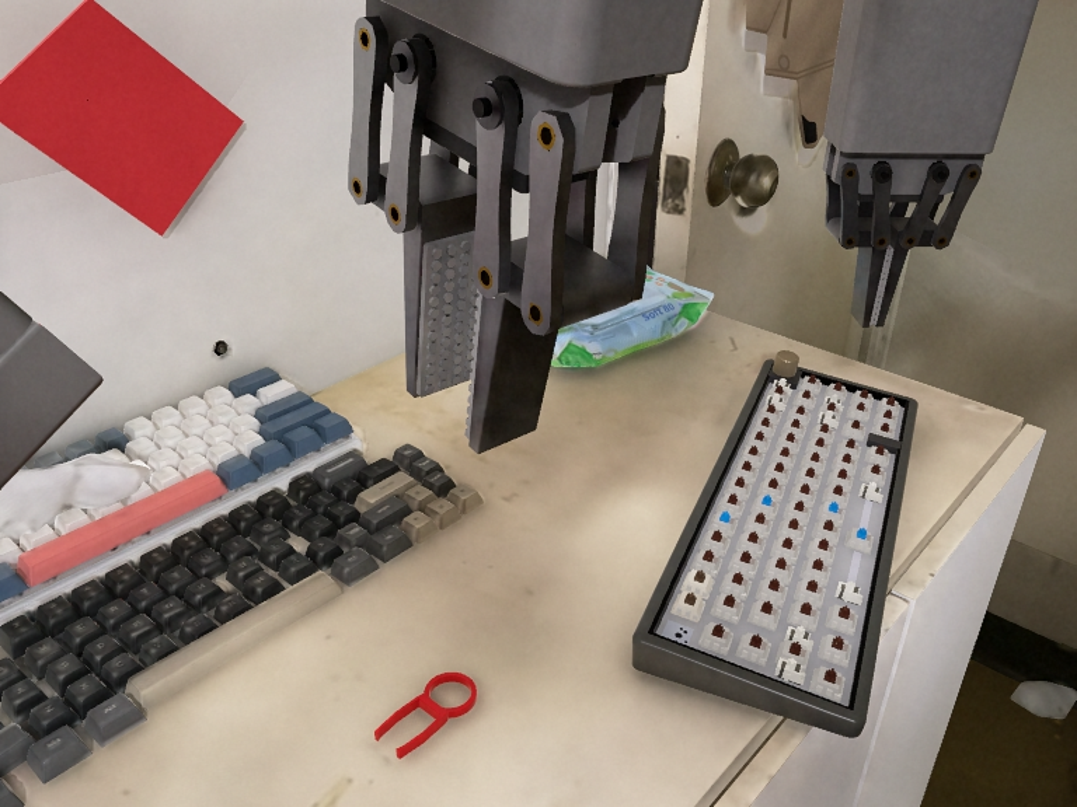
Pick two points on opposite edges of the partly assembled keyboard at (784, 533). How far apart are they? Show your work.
Actual span ~ 11.5 cm
Endpoints: (695, 505), (891, 568)
Apparent span = sqrt((891 - 695)**2 + (568 - 505)**2) = 206 px
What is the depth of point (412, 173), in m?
0.26
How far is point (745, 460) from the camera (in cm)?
61.3
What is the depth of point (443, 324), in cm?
29.0
